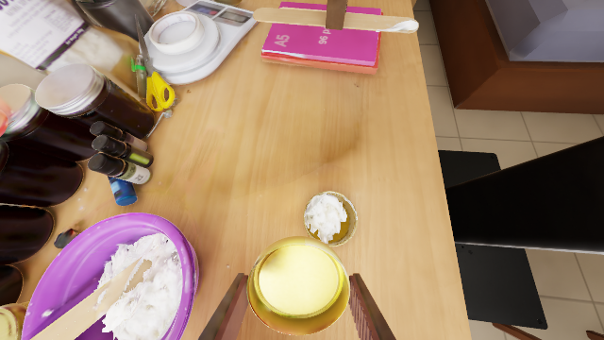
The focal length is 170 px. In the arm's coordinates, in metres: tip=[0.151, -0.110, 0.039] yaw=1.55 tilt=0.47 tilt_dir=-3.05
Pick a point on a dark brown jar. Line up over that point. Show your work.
Dark brown jar: at (19, 184)
Going straight down, the gripper lands at: (304, 258)
Offset right in the image ≈ -0.351 m
Offset up in the image ≈ 0.087 m
Image right, in the arm's axes = (cos(yaw), sin(yaw)) = (cos(1.55), sin(1.55)) = (0.021, 1.000)
Image up, in the arm's axes = (-sin(yaw), cos(yaw)) = (-1.000, 0.021)
Move = offset right × image right + offset up × image up = -0.351 × (0.021, 1.000) + 0.087 × (-1.000, 0.021) = (-0.094, -0.349) m
Goal = tip + move = (0.151, -0.110) + (-0.094, -0.349) = (0.057, -0.459) m
Length of the move = √((-0.094)² + (-0.349)²) = 0.361 m
Lined up already (within 0.02 m)? 0.361 ≥ 0.02, so no
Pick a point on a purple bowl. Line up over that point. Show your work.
Purple bowl: at (84, 274)
Going straight down, the gripper lands at: (304, 258)
Offset right in the image ≈ -0.243 m
Offset up in the image ≈ -0.013 m
Image right, in the arm's axes = (cos(yaw), sin(yaw)) = (cos(1.55), sin(1.55)) = (0.021, 1.000)
Image up, in the arm's axes = (-sin(yaw), cos(yaw)) = (-1.000, 0.021)
Move = offset right × image right + offset up × image up = -0.243 × (0.021, 1.000) + (-0.013) × (-1.000, 0.021) = (0.008, -0.243) m
Goal = tip + move = (0.151, -0.110) + (0.008, -0.243) = (0.159, -0.353) m
Length of the move = √(0.008² + (-0.243)²) = 0.243 m
Lined up already (within 0.02 m)? 0.243 ≥ 0.02, so no
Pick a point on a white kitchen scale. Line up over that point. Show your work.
White kitchen scale: at (181, 70)
Going straight down, the gripper lands at: (304, 258)
Offset right in the image ≈ -0.214 m
Offset up in the image ≈ 0.299 m
Image right, in the arm's axes = (cos(yaw), sin(yaw)) = (cos(1.55), sin(1.55)) = (0.021, 1.000)
Image up, in the arm's axes = (-sin(yaw), cos(yaw)) = (-1.000, 0.021)
Move = offset right × image right + offset up × image up = -0.214 × (0.021, 1.000) + 0.299 × (-1.000, 0.021) = (-0.303, -0.208) m
Goal = tip + move = (0.151, -0.110) + (-0.303, -0.208) = (-0.152, -0.318) m
Length of the move = √((-0.303)² + (-0.208)²) = 0.368 m
Lined up already (within 0.02 m)? 0.368 ≥ 0.02, so no
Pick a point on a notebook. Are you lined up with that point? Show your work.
Notebook: at (296, 60)
Going straight down, the gripper lands at: (304, 258)
Offset right in the image ≈ -0.013 m
Offset up in the image ≈ 0.329 m
Image right, in the arm's axes = (cos(yaw), sin(yaw)) = (cos(1.55), sin(1.55)) = (0.021, 1.000)
Image up, in the arm's axes = (-sin(yaw), cos(yaw)) = (-1.000, 0.021)
Move = offset right × image right + offset up × image up = -0.013 × (0.021, 1.000) + 0.329 × (-1.000, 0.021) = (-0.329, -0.006) m
Goal = tip + move = (0.151, -0.110) + (-0.329, -0.006) = (-0.178, -0.116) m
Length of the move = √((-0.329)² + (-0.006)²) = 0.329 m
Lined up (within 0.02 m)? 0.329 ≥ 0.02, so no
